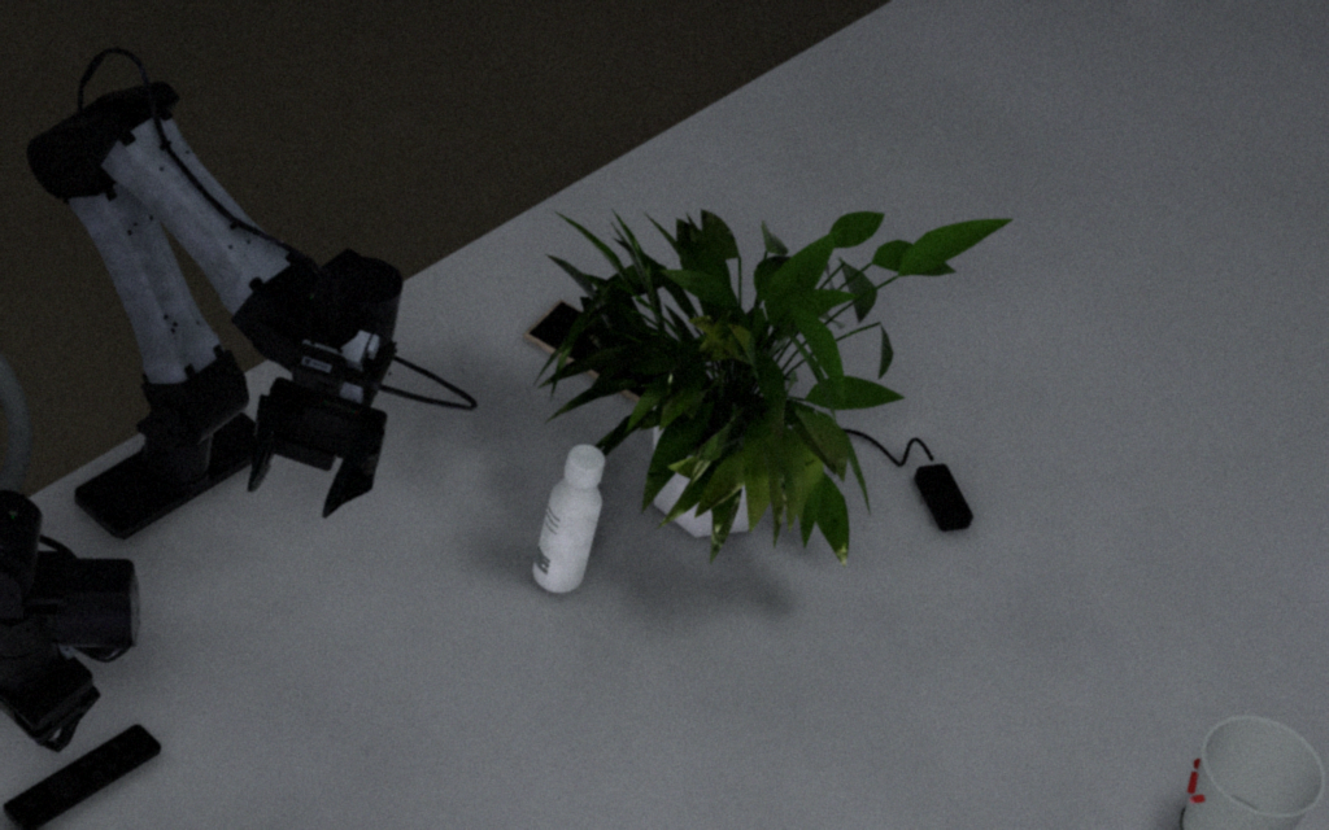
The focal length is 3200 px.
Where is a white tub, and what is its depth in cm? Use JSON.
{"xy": [1267, 763], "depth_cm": 299.2}
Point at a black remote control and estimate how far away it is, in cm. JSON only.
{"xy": [114, 752], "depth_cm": 281.4}
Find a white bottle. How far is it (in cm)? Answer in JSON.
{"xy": [562, 521], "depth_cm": 299.3}
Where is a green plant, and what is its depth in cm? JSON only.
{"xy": [761, 458], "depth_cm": 295.7}
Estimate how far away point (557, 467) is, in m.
3.181
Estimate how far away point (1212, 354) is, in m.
3.489
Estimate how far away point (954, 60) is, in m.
3.770
